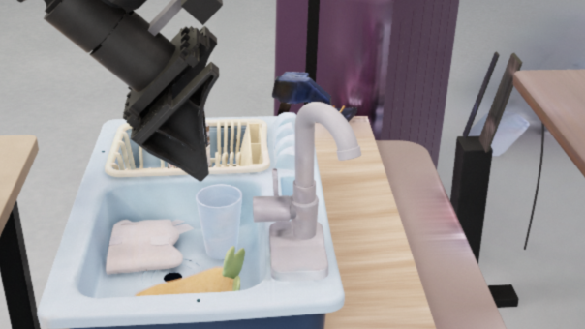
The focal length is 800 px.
What is the depth value of the yellow dish rack located at (259, 156) in mm? Return JSON. Answer: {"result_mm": 981}
How far from the camera would you say the pale pink cloth located at (147, 242) is in mm? Return JSON. Answer: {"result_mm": 871}
If you stretched a string from the pale pink cloth located at (147, 242) straight to pixel (148, 205), how long would it be in mm? Return JSON. Answer: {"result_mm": 62}
I'd like the distance from the camera to the gray toy faucet knob located at (273, 206). Measure in mm. Return JSON. Answer: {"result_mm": 764}
Camera-to-blue cup located at (214, 204) range in mm? Return JSON. Answer: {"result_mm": 871}
What depth would a depth sensor at the camera report for pixel (198, 167) in mm? Return JSON. Answer: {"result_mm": 773}
Compute the depth of the gray toy faucet spout located at (302, 180) in camera coordinates. Measure in mm. Return JSON. Answer: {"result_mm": 752}
